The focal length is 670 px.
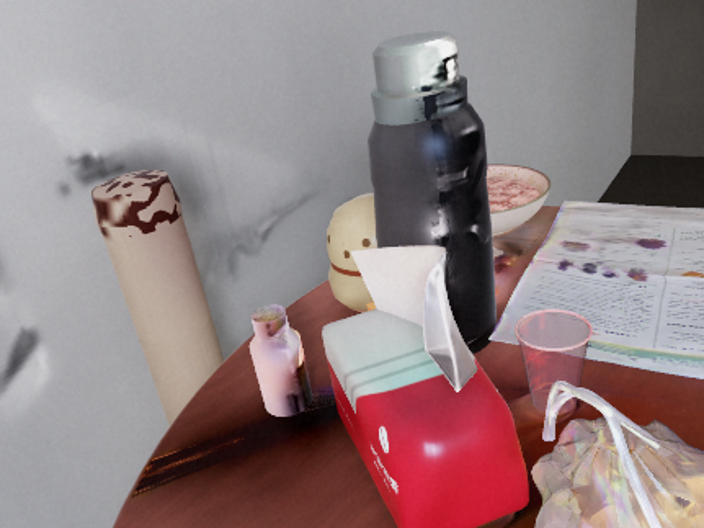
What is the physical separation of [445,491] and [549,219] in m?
0.559

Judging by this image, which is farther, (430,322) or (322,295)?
(322,295)

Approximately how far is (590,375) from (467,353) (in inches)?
7.35

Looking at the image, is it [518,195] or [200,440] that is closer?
[200,440]

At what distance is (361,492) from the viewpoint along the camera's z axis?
52.5 centimetres

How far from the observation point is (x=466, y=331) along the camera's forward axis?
64.7 centimetres

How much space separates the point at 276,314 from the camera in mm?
595

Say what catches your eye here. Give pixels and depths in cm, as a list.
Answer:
- red tissue pack [445, 461]: 44.0 cm
- clear plastic cup [548, 345]: 59.2 cm
- small bottle [280, 393]: 61.0 cm

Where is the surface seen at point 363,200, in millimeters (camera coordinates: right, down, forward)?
(13, -72, 751)

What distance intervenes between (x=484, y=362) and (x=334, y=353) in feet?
0.613

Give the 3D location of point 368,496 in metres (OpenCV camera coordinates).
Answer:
(0.013, 0.182, 0.521)

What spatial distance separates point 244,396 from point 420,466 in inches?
10.64

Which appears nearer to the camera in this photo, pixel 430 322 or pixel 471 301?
pixel 430 322

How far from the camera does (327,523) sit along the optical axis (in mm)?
502

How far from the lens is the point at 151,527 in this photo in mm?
525

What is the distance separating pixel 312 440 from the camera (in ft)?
1.933

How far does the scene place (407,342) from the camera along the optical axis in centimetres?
52.6

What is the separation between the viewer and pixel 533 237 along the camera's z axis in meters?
0.881
